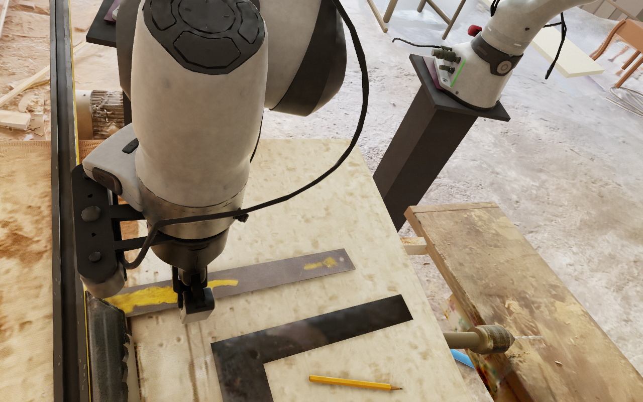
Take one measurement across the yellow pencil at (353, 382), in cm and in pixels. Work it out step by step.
True size ≈ 11.9 cm
Edge pixels: (308, 378), (403, 388)
Apparent size = √((403 − 308)² + (388 − 378)²) = 96 px
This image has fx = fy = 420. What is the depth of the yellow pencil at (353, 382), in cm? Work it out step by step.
Distance = focal length × true size / apparent size = 420 × 11.9 / 96 = 52.1 cm
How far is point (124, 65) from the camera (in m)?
0.290
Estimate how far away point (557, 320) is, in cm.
80.2
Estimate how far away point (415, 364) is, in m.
0.534
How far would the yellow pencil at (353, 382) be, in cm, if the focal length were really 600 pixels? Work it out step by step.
Distance = focal length × true size / apparent size = 600 × 11.9 / 96 = 74.4 cm
